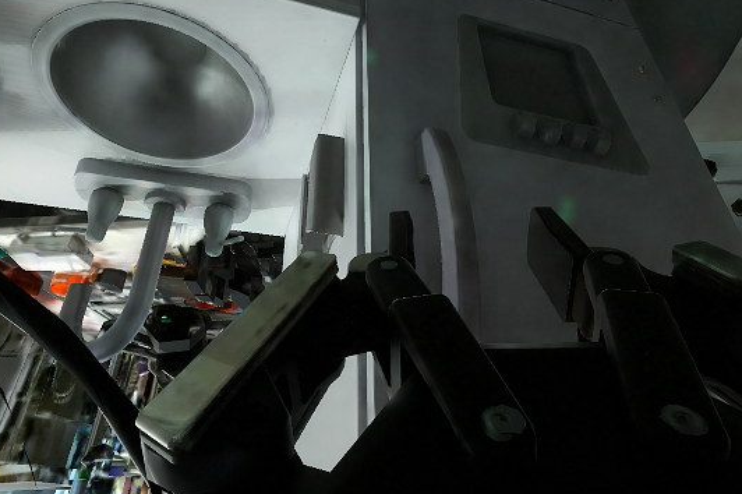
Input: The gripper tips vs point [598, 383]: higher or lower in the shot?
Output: Higher.
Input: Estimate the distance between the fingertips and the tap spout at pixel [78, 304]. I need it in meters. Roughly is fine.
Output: 0.40 m.
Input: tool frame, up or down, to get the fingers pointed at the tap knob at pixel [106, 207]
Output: Down.
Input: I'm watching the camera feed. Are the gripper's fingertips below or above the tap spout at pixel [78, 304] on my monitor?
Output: Above.
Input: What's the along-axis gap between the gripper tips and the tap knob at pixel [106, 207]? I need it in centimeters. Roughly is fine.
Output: 23 cm.
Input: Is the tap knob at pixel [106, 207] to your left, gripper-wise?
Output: Yep.
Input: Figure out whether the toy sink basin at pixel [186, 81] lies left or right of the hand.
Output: Left.
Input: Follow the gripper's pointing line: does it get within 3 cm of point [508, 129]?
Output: Nope.
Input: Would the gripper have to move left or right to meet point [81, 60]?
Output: Left.
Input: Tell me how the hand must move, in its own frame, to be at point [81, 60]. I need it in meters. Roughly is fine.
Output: Left: 0.26 m; up: 0.04 m; forward: 0.22 m.
